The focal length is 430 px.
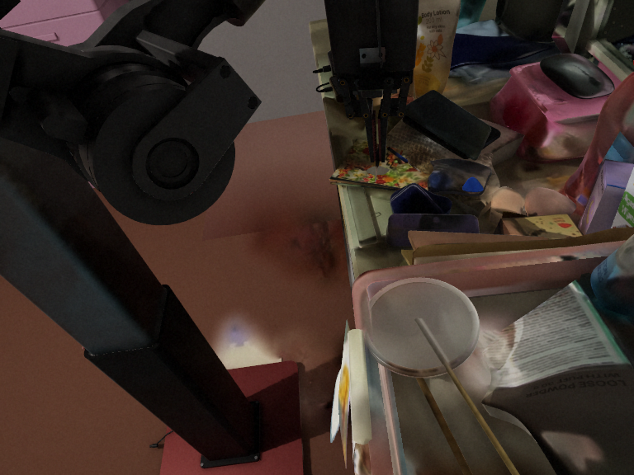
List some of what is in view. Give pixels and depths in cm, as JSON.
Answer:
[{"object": "black computer mouse", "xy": [588, 85], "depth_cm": 57.0}, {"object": "dark blue-grey slab", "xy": [452, 124], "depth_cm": 62.5}, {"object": "translucent tub", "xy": [394, 339], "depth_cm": 30.9}]

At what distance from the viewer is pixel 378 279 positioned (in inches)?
13.74

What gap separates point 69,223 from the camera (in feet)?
2.062

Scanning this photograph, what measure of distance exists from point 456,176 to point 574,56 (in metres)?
0.259

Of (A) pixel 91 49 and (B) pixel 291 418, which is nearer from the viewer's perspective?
(A) pixel 91 49

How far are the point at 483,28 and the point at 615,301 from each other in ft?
2.290

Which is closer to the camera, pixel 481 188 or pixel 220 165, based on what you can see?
pixel 220 165

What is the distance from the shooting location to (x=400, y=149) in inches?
25.81

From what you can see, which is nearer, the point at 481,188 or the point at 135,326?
the point at 481,188

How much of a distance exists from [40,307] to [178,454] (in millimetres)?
921

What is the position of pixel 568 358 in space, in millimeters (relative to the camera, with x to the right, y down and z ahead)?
(160, 77, 271)

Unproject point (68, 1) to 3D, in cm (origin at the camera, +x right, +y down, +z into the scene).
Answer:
(-105.5, -100.6, 181.2)

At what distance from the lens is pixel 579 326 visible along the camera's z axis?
294mm

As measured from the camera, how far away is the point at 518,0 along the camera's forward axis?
814 mm

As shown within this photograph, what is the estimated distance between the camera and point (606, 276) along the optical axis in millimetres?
317

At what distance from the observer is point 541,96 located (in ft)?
1.942

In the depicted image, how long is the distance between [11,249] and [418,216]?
573mm

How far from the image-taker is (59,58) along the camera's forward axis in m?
0.200
